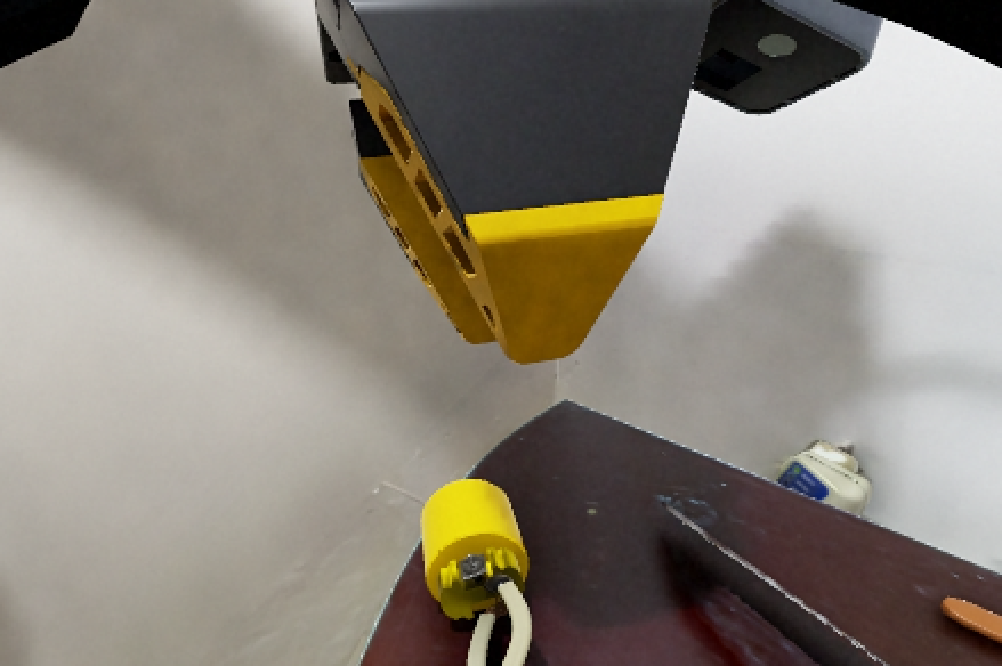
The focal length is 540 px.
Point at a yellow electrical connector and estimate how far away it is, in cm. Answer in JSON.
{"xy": [482, 514], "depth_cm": 16.5}
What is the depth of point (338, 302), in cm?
49.8
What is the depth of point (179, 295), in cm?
42.7
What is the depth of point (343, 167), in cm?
45.9
